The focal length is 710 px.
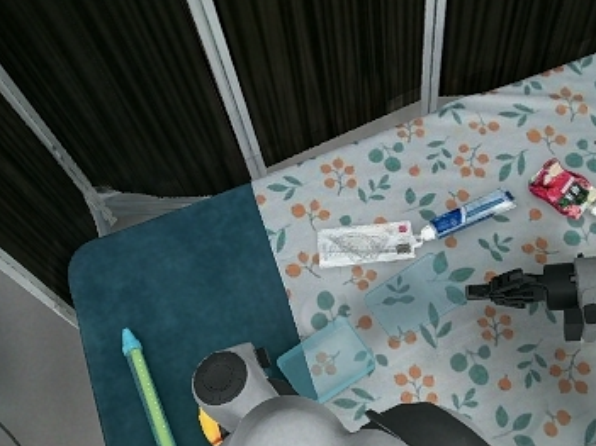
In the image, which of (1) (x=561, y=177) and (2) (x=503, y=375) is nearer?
(2) (x=503, y=375)

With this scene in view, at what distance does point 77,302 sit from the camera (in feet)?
4.447

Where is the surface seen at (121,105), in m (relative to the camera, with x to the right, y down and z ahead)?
(-0.408, -0.272, 1.689)

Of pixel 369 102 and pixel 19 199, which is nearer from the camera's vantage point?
pixel 19 199

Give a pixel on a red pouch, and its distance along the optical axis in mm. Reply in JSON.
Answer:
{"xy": [569, 190], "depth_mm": 1302}

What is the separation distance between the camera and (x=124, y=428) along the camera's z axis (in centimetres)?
124.0

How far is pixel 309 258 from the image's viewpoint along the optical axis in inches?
52.38

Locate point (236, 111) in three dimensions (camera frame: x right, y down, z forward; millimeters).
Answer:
(-143, -264, 1695)

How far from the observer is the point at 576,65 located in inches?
56.82

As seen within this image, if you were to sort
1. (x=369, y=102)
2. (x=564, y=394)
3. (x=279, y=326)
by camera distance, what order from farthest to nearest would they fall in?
(x=369, y=102), (x=279, y=326), (x=564, y=394)

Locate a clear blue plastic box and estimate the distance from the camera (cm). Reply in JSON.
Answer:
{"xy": [316, 370], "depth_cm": 123.6}

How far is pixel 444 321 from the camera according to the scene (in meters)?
1.244

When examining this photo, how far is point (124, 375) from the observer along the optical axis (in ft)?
4.203

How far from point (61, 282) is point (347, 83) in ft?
2.717

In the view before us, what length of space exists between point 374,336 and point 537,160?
476mm

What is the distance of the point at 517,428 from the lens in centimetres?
114.9

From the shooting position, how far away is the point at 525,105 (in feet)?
4.641

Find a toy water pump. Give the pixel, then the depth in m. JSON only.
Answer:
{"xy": [131, 343], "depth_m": 1.273}

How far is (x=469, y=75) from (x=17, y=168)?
115.3cm

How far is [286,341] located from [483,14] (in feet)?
3.151
